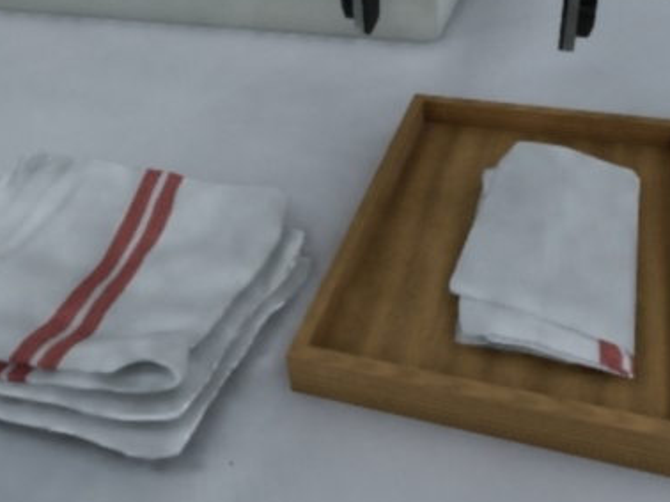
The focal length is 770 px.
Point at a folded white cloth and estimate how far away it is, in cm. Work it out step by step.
Location: (575, 254)
Edges: (468, 236), (636, 270)
Size in the image = √((636 − 468)² + (270 − 236)²) = 171 px
Actual size ≈ 8.7 cm
Depth = focal length × actual size / size in the image = 770 × 8.7 / 171 = 39.2 cm
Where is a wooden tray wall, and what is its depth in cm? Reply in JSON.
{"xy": [319, 330], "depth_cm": 37.2}
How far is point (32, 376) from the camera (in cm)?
34.6
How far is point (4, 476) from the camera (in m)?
0.34
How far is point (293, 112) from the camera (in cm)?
57.9
